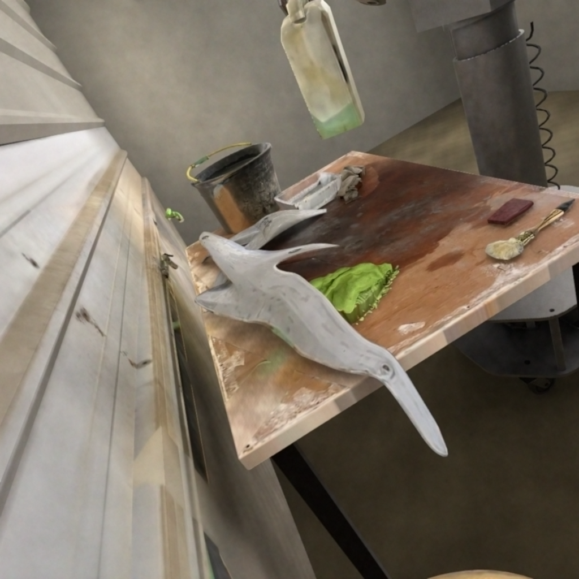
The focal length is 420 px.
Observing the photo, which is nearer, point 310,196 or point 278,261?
point 278,261

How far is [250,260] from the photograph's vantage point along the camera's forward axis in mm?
1004

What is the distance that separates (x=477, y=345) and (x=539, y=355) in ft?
0.566

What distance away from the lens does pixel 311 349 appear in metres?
0.669

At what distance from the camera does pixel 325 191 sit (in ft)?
3.923

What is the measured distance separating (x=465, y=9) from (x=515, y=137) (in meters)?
0.320

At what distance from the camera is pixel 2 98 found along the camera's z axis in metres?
1.005

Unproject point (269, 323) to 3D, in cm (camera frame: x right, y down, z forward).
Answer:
(-3.5, 6.1, 74.8)

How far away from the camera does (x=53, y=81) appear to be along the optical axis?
2029mm

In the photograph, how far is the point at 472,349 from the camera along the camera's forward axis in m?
1.308

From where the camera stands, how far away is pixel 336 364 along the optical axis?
624 mm

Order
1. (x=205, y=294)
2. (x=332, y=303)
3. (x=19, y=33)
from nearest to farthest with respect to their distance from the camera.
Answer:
(x=332, y=303) < (x=205, y=294) < (x=19, y=33)

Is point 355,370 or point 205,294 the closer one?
point 355,370

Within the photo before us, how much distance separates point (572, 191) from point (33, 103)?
174.7 cm

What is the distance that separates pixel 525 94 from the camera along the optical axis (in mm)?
990

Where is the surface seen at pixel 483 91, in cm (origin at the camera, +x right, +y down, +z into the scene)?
(46.1, -47.1, 99.2)

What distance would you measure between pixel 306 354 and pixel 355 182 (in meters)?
0.689
